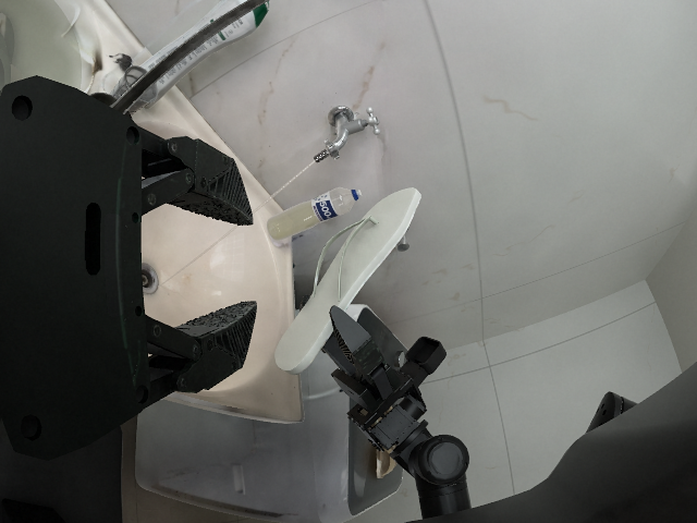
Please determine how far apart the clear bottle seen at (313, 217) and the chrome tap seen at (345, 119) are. The distance from the clear bottle seen at (313, 217) to the chrome tap seen at (345, 119) is 22.1 cm.
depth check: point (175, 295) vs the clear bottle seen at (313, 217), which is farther Of point (175, 295) and the clear bottle seen at (313, 217), the one with the larger depth is the clear bottle seen at (313, 217).
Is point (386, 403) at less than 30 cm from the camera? no
